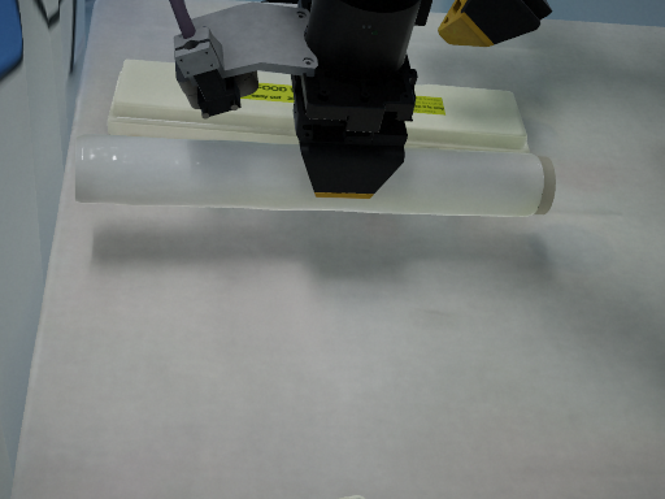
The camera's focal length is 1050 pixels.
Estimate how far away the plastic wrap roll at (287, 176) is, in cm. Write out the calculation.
Real size ≈ 30.1 cm
Endpoints: (75, 168), (555, 188)
Apparent size = √((555 − 75)² + (188 − 168)²) = 480 px
Distance from the camera = focal length × real size ÷ apparent size = 1050 × 30.1 ÷ 480 = 65.8 cm
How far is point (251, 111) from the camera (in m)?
0.81
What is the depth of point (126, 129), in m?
0.80
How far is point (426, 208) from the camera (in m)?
0.67
